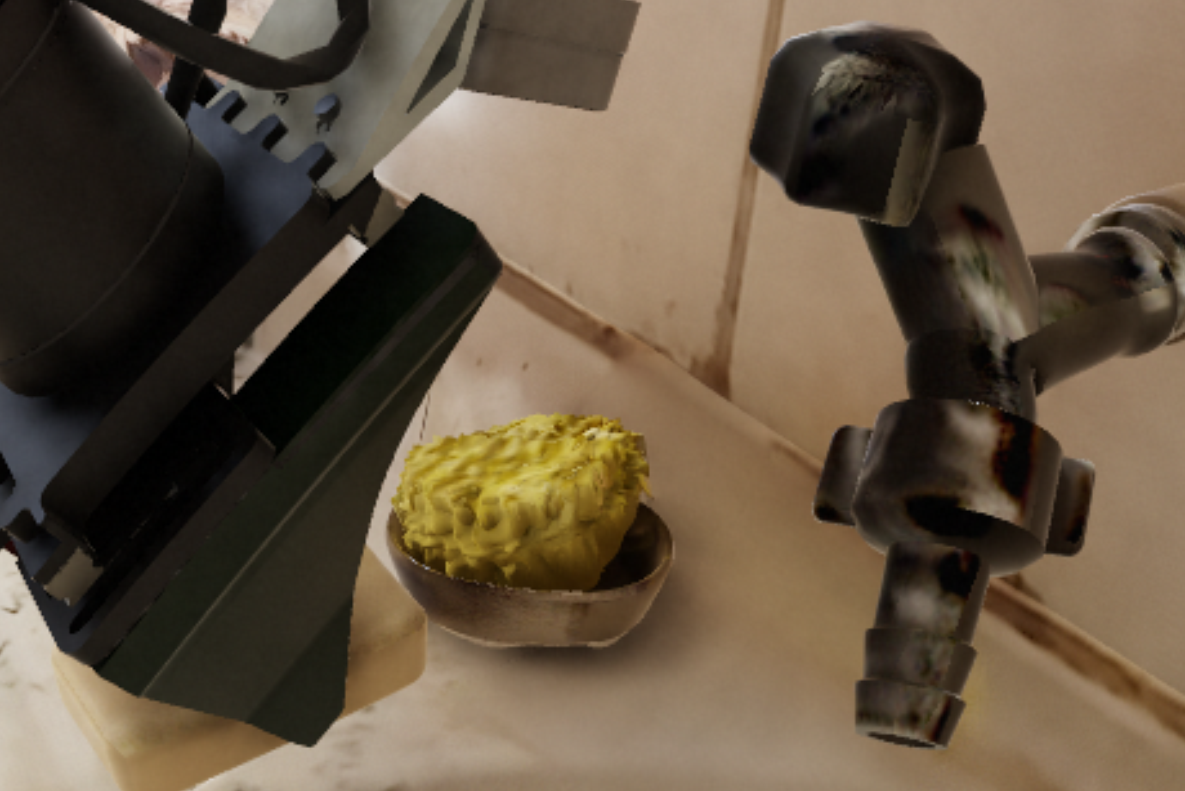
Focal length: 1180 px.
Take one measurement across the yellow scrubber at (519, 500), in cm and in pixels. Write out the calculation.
Real size ≈ 7.9 cm
Edge pixels: (397, 493), (638, 507)
Size in the image = √((638 - 397)² + (507 - 493)²) = 241 px
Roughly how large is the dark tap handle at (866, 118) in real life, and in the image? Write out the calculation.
Real size ≈ 2.8 cm
Edge pixels: (762, 92), (968, 144)
Size in the image = √((968 - 762)² + (144 - 92)²) = 212 px
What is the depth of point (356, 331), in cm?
19.0
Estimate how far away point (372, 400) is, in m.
0.19
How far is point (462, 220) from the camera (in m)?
0.20
